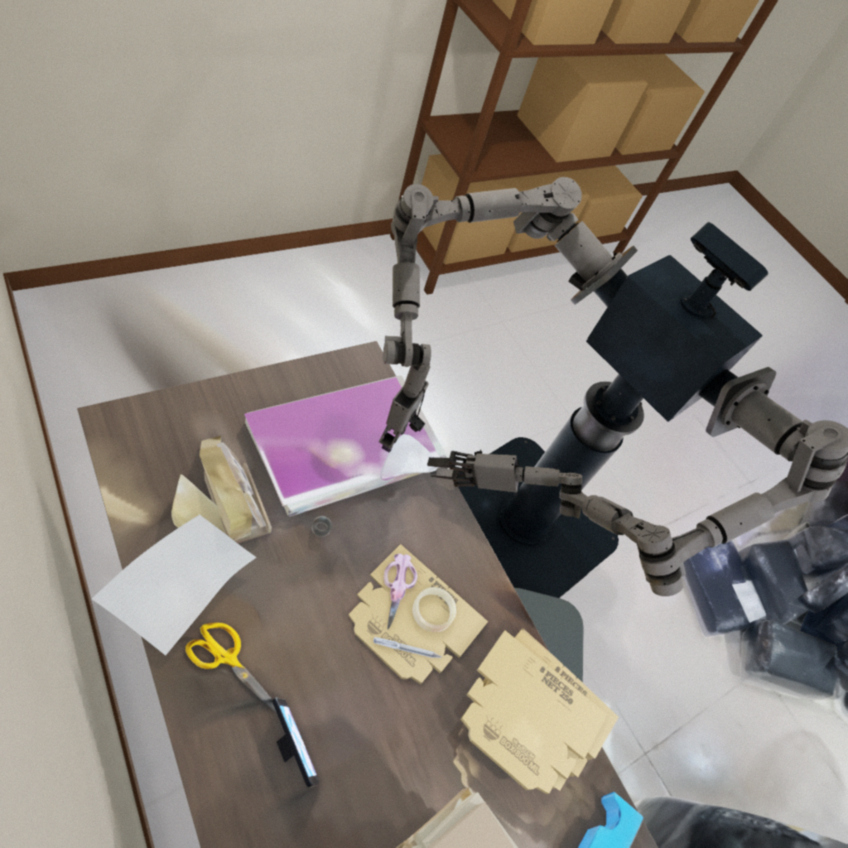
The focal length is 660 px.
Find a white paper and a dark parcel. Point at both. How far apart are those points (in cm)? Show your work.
White paper: at (196, 555), depth ≈ 134.6 cm
Dark parcel: at (767, 650), depth ≈ 231.1 cm
Offset across the image ≈ 173.7 cm
Depth offset = 231.1 − 134.6 = 96.5 cm
Straight-line distance = √(offset across the image² + depth offset²) = √(173.7² + 96.5²) = 198.7 cm
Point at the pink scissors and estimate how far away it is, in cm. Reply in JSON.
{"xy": [395, 591], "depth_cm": 144.2}
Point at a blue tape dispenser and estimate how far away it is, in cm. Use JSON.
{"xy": [614, 830], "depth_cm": 124.0}
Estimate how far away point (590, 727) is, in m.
1.326
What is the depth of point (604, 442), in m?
1.741
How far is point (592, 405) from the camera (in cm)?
170.4
